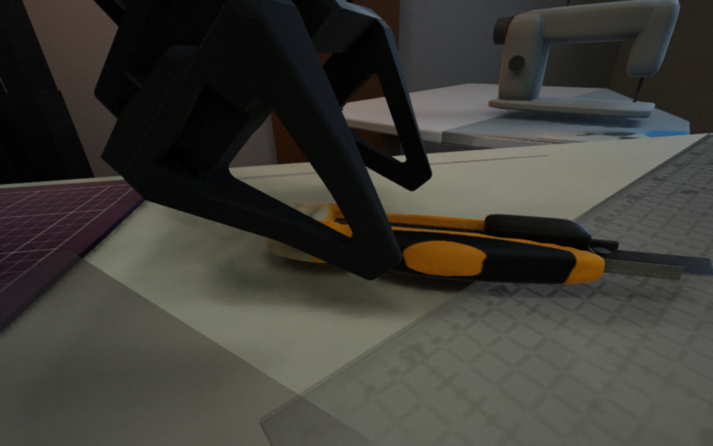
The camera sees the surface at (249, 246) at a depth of eighteen centimetres.
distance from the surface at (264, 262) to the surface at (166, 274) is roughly four centimetres
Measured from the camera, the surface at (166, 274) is sixteen centimetres away.
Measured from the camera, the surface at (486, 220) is fifteen centimetres away.
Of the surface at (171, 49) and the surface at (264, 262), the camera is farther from the surface at (264, 262).
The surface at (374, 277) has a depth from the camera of eleven centimetres.
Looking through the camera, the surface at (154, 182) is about ten centimetres away.
